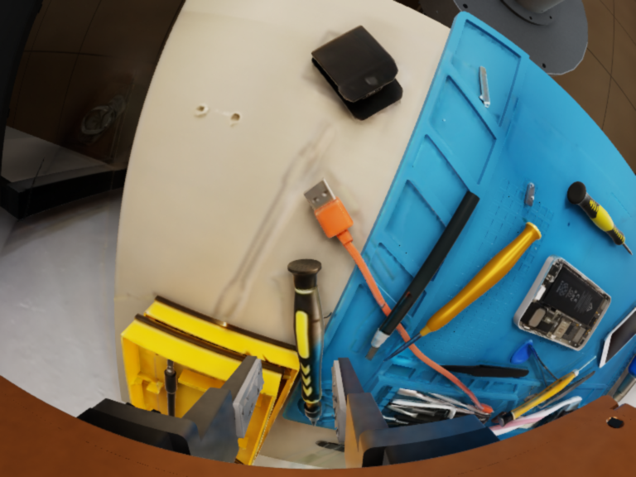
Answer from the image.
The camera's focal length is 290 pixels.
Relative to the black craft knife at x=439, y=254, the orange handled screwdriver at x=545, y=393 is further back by 39 mm.
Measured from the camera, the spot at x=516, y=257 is 141 mm away.
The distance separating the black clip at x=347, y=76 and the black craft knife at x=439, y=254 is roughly 100 mm.
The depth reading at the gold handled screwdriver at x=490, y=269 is 145 mm.
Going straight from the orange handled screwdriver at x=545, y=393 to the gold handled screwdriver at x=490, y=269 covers 174 mm.
